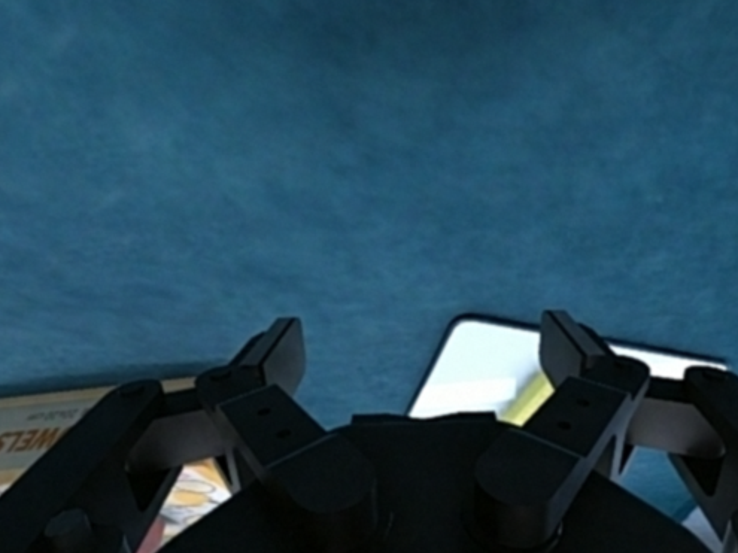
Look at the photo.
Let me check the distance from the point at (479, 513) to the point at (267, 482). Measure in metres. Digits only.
0.033
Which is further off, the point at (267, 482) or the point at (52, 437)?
point at (52, 437)
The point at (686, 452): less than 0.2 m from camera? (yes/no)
Yes
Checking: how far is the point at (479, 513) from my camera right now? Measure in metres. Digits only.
0.056
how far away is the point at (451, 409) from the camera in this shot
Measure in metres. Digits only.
0.336
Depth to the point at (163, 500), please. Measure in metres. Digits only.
0.100
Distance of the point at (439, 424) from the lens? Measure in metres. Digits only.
0.082
